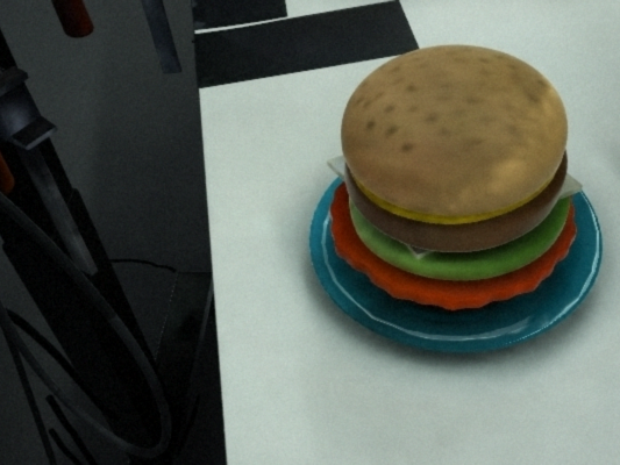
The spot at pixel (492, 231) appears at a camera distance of 196 mm.
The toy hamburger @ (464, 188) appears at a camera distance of 187 mm.
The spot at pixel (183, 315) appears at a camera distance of 1130 mm.
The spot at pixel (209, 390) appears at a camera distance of 1129 mm.
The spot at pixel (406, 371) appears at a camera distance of 220 mm.
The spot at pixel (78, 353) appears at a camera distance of 764 mm.
